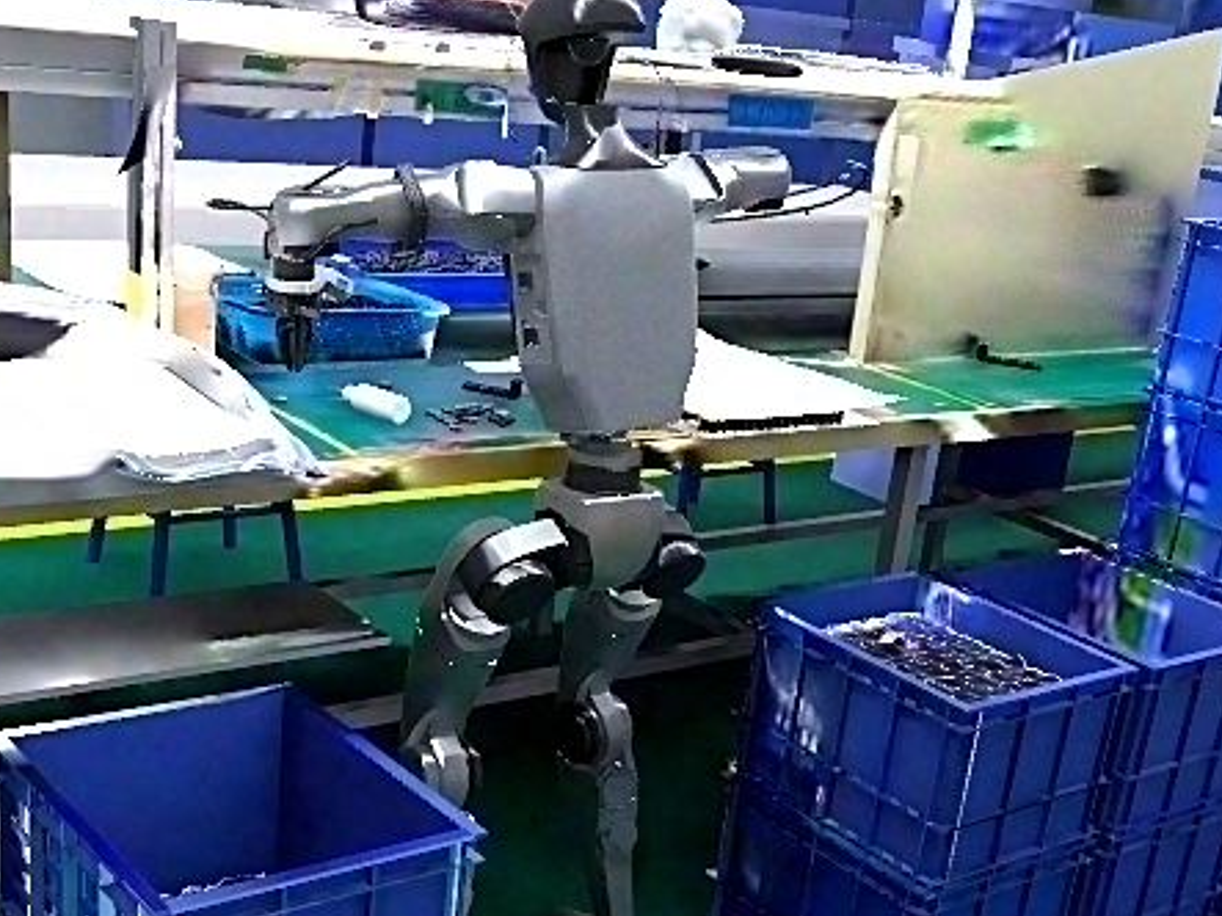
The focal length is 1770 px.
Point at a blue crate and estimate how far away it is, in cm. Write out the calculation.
Position in the image: (1002, 760)
Opposite edges: (753, 653), (1095, 807)
Span in pixels = √((1095 − 753)² + (807 − 653)²) = 375 px
Actual span ≈ 51.8 cm
Distance from the camera = focal length × actual span ÷ span in pixels = 1770 × 51.8 ÷ 375 = 244.5 cm
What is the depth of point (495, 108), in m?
2.283
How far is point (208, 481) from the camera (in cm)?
175.5
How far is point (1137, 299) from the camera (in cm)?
323.1
